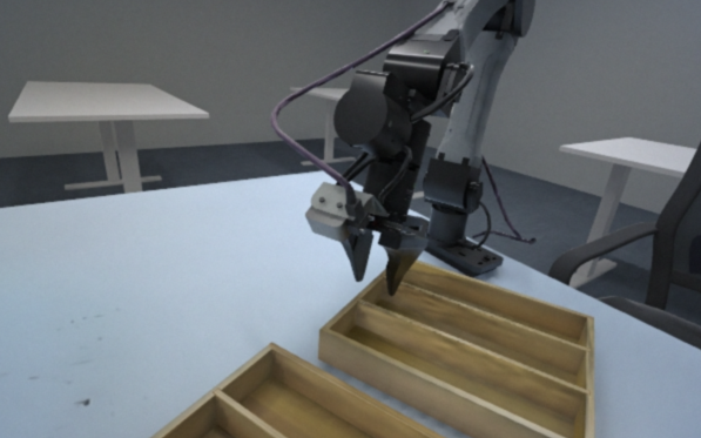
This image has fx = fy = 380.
Is point column 388, row 202 at less than 0.3 meters from the camera? (yes/no) no
What distance separates point column 398, row 122 from the camera? Reply in plain English. I'd say 0.360 meters.
Please compare point column 416, row 304 and the wooden utensil box at column 490, row 378 and say which is nearer to the camera. Reply in plain English. That's the wooden utensil box at column 490, row 378.
